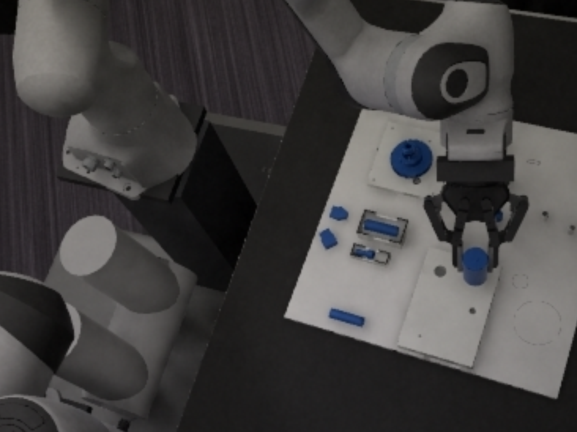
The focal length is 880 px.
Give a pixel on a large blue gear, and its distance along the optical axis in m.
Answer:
[409, 169], 1.279 m

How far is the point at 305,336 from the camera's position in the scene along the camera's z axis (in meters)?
1.234

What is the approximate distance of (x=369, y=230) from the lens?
127.0 cm

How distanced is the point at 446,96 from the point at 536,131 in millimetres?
361

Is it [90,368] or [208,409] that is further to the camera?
[90,368]

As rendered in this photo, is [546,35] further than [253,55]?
No

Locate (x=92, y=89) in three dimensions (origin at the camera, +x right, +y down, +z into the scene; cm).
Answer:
(-23.5, -15.2, 105.4)

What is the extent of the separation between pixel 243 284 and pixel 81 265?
27.7 cm

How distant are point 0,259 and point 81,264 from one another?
0.985 metres

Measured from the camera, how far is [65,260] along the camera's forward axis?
1393mm

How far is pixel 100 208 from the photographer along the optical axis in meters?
2.271

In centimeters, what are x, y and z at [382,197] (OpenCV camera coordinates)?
(13.8, -2.7, 129.1)

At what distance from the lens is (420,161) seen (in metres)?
1.276

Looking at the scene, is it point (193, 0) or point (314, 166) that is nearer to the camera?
point (314, 166)

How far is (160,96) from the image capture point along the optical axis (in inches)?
50.65

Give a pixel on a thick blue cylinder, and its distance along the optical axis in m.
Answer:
(475, 262), 1.126 m

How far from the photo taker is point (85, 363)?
134.9 centimetres

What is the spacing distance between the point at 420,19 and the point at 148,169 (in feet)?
1.623

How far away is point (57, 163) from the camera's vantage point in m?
2.357
